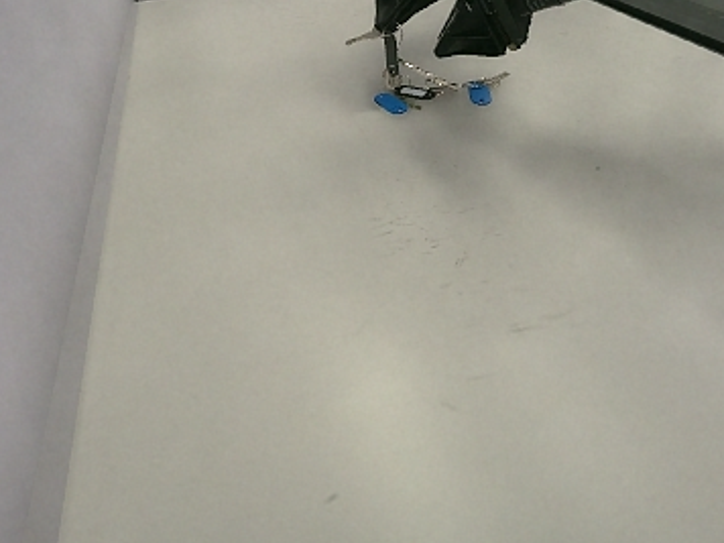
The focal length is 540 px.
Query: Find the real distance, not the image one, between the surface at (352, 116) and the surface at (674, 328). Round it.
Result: 37 cm.
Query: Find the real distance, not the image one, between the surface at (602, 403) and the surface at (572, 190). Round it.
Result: 21 cm.
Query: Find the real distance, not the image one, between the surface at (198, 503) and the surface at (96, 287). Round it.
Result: 20 cm.
